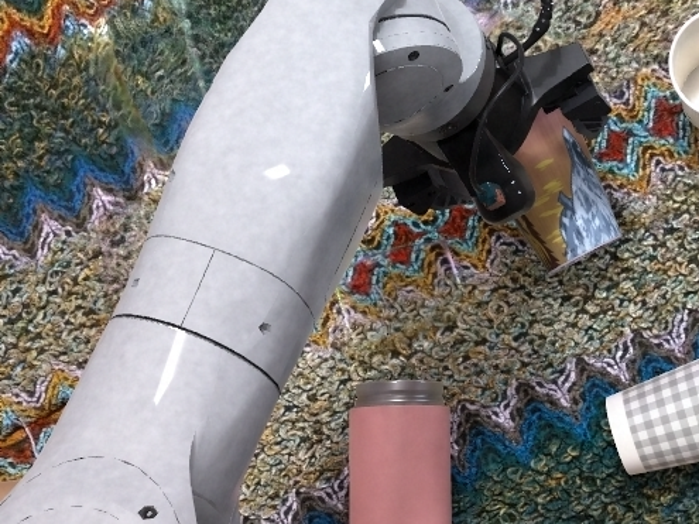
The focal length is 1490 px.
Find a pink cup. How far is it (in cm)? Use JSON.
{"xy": [415, 420], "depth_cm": 96.1}
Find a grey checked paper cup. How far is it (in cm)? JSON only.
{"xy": [667, 415], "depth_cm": 95.2}
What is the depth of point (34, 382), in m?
1.048
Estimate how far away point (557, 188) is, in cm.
98.0
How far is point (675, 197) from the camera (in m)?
1.040
